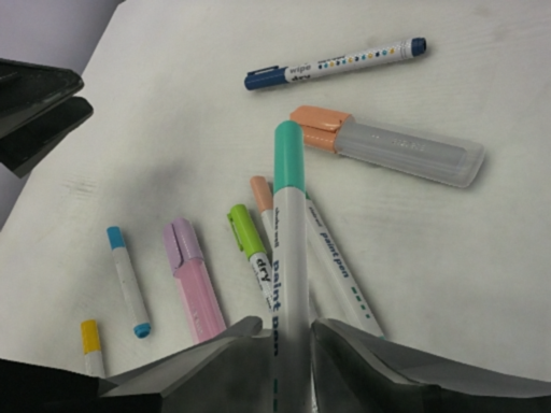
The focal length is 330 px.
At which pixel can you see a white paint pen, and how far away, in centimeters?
(339, 271), 17.3 centimeters

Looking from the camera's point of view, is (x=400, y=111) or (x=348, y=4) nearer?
(x=400, y=111)

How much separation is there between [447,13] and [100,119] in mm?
450

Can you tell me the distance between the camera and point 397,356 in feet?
0.180

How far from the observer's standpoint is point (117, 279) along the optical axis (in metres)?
0.304

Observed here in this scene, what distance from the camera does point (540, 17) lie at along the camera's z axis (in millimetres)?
174

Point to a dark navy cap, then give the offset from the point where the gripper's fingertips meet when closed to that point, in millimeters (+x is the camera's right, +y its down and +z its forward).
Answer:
(250, 82), offset (-26, -136, 183)

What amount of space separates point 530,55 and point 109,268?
35.4 cm

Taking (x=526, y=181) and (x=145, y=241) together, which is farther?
(x=145, y=241)

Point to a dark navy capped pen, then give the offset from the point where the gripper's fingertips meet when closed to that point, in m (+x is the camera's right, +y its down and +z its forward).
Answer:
(368, 60), offset (0.056, -0.128, 0.121)

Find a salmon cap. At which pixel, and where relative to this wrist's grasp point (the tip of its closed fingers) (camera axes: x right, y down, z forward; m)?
(260,184), offset (-0.015, -0.047, 0.132)

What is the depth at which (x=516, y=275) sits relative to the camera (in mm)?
140

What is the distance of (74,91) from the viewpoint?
233 millimetres

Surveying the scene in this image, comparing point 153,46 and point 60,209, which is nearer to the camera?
point 60,209

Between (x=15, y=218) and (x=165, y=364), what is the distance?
0.648 meters

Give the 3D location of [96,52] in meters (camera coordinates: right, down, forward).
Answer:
(-0.335, -0.288, 0.619)

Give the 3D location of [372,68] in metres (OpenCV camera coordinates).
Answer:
(0.066, -0.094, 0.226)

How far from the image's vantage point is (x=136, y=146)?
38.2 centimetres

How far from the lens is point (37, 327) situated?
1.169ft

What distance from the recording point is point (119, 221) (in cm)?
34.1

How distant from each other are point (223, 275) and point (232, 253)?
17 millimetres

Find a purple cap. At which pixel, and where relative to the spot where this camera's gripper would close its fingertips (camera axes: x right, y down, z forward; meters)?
[185,243], offset (-0.071, -0.004, 0.146)
